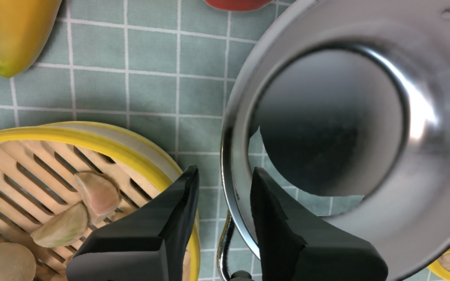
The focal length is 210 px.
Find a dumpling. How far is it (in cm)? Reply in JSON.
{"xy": [64, 235], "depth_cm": 17.0}
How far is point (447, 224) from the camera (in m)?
0.215
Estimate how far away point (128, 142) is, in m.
0.175
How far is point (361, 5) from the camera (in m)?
0.184
